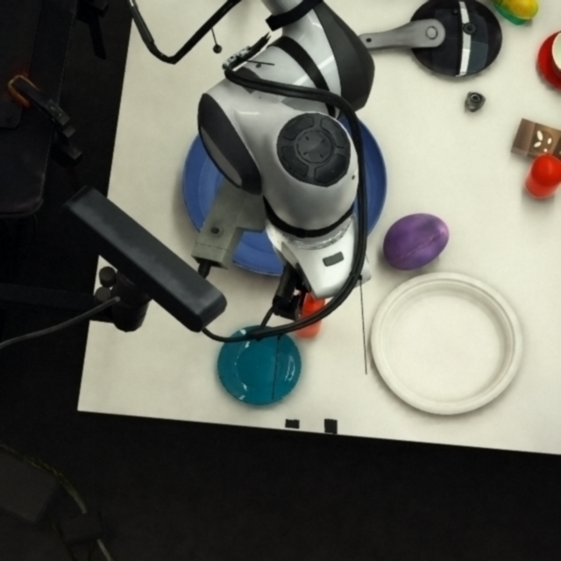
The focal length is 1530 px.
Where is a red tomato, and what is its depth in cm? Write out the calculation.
Location: (541, 177)
Opposite edges: (534, 197), (555, 156)
Size in pixels = sqrt((555 - 534)^2 + (197 - 156)^2) = 46 px
Actual size ≈ 6.0 cm
Distance from the camera = focal length * actual size / size in pixels = 1530 * 6.0 / 46 = 199.6 cm
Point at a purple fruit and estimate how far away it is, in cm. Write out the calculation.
Location: (404, 242)
Opposite edges: (384, 255), (447, 224)
Size in pixels = sqrt((447 - 384)^2 + (255 - 224)^2) = 70 px
Actual size ≈ 8.4 cm
Distance from the camera = focal length * actual size / size in pixels = 1530 * 8.4 / 70 = 183.6 cm
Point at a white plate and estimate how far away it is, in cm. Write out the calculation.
Location: (417, 336)
Opposite edges: (371, 343), (522, 343)
Size in pixels = 522 - 371 = 151 px
Actual size ≈ 17.9 cm
Distance from the camera = focal length * actual size / size in pixels = 1530 * 17.9 / 151 = 181.4 cm
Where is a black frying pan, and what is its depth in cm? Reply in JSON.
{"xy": [436, 37], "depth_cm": 196.6}
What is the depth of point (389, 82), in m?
1.97
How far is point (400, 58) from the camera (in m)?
1.98
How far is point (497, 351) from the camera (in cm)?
182.5
